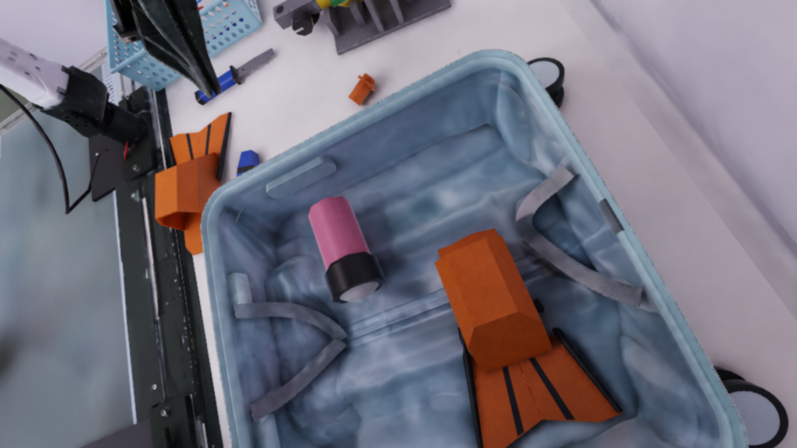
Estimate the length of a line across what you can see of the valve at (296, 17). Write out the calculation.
Real span: about 7.2 cm
Edges: (273, 17), (318, 17)
Span in the image = 318 - 273 = 45 px
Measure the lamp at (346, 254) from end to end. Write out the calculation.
Real span: about 13.6 cm
Edges: (327, 197), (362, 300)
Span in the image = sqrt((362 - 327)^2 + (300 - 197)^2) = 109 px
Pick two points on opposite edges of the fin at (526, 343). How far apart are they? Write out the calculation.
Real span: about 19.9 cm
Edges: (497, 232), (547, 419)
Span in the image = sqrt((547 - 497)^2 + (419 - 232)^2) = 194 px
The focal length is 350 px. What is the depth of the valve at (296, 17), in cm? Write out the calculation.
Distance = focal length * real span / span in the image = 350 * 7.2 / 45 = 56.0 cm
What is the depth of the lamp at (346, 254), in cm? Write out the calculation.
Distance = focal length * real span / span in the image = 350 * 13.6 / 109 = 43.7 cm
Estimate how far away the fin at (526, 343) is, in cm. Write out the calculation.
Distance = focal length * real span / span in the image = 350 * 19.9 / 194 = 35.9 cm
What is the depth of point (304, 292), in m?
0.466
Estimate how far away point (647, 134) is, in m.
0.417
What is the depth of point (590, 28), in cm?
46.9
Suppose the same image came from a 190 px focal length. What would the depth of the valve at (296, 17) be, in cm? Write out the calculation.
Distance = focal length * real span / span in the image = 190 * 7.2 / 45 = 30.4 cm
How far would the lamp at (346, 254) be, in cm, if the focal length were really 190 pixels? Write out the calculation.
Distance = focal length * real span / span in the image = 190 * 13.6 / 109 = 23.7 cm
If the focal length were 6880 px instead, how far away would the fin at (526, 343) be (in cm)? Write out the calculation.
Distance = focal length * real span / span in the image = 6880 * 19.9 / 194 = 705.7 cm
